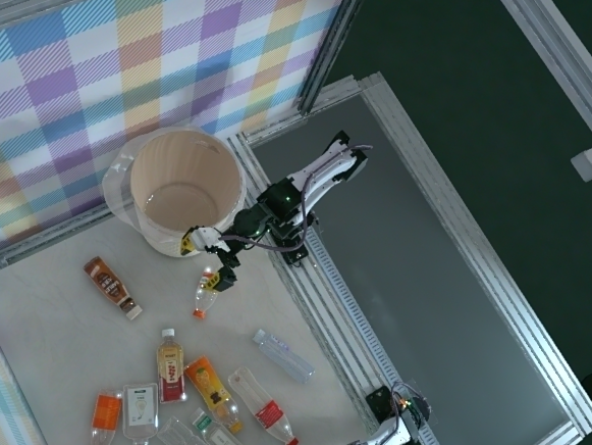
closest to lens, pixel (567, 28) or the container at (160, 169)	pixel (567, 28)
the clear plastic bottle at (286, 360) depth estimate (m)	1.76
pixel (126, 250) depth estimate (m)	1.81
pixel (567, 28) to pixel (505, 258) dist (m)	1.91
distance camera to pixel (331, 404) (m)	1.80
